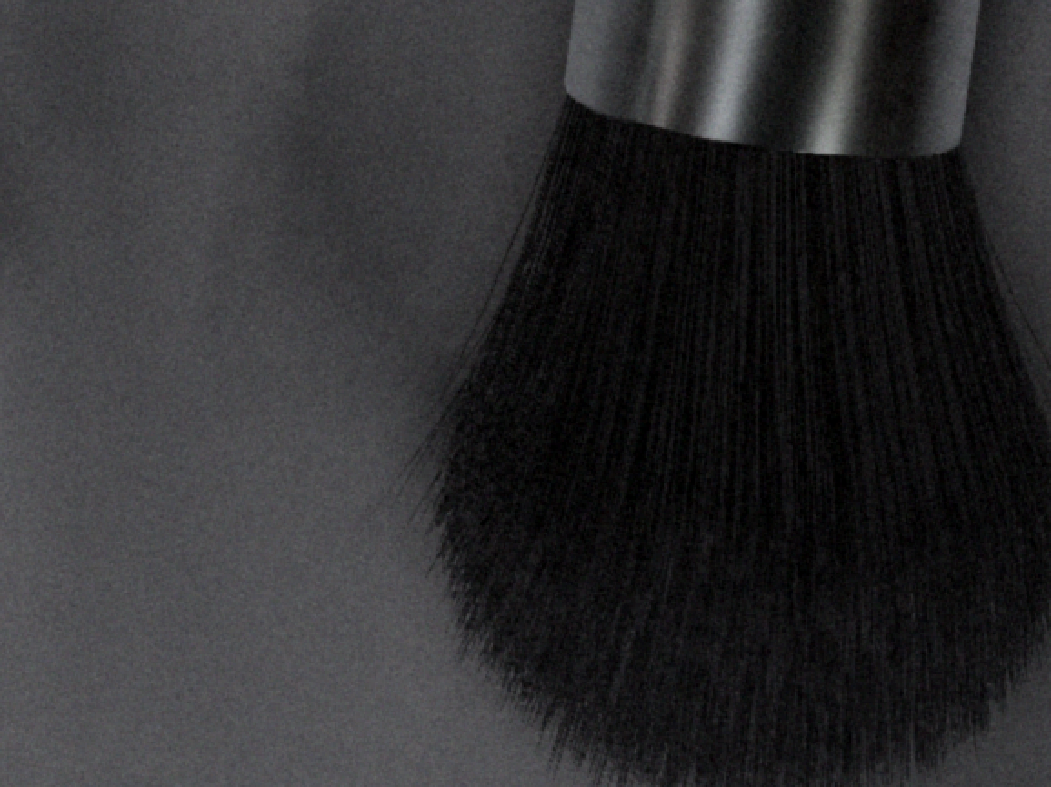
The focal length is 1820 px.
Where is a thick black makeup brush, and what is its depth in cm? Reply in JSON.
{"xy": [817, 415], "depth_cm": 8.6}
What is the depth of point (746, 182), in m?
0.083
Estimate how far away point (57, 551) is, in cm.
11.7
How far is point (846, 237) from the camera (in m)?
0.084
